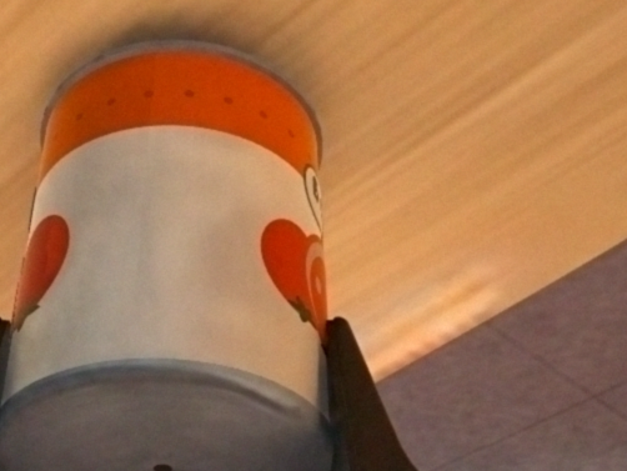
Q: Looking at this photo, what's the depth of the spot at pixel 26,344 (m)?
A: 0.143 metres
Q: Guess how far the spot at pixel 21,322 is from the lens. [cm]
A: 14.7 centimetres
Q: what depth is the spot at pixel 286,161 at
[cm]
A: 16.4 centimetres
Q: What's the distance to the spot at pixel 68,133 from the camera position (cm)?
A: 16.5 centimetres
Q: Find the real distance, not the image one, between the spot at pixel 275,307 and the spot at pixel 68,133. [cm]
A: 4.4 centimetres
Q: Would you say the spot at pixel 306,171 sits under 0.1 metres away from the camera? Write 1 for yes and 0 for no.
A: 0
